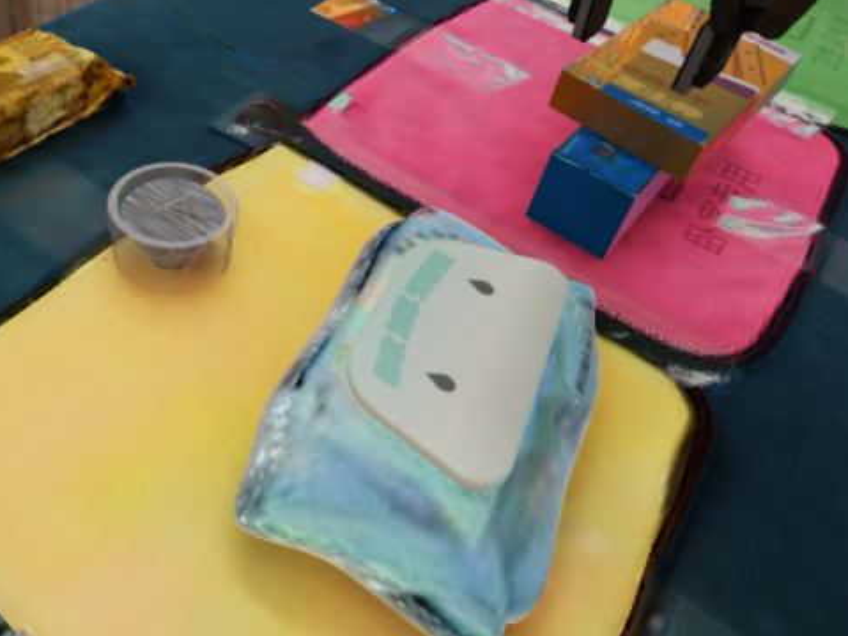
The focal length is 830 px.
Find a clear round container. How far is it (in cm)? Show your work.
Location: (190, 277)
Endpoints: (115, 265), (226, 269)
Span in the image = √((226 − 115)² + (269 − 265)²) = 111 px
True span ≈ 5.4 cm
Distance from the camera = focal length × true span ÷ span in the image = 830 × 5.4 ÷ 111 = 40.4 cm
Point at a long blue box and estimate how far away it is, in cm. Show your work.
Location: (586, 170)
Endpoints: (566, 240), (621, 147)
Span in the image = √((621 − 566)² + (240 − 147)²) = 108 px
True span ≈ 6.0 cm
Distance from the camera = focal length × true span ÷ span in the image = 830 × 6.0 ÷ 108 = 46.1 cm
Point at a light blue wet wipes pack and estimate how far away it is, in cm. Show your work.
Location: (425, 420)
Endpoints: (304, 345), (564, 493)
Span in the image = √((564 − 304)² + (493 − 345)²) = 299 px
True span ≈ 11.5 cm
Distance from the camera = focal length × true span ÷ span in the image = 830 × 11.5 ÷ 299 = 31.9 cm
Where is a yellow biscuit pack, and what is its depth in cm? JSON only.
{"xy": [36, 85], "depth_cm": 45.9}
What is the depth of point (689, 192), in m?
0.528
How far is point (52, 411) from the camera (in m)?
0.355
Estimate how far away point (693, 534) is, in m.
0.356
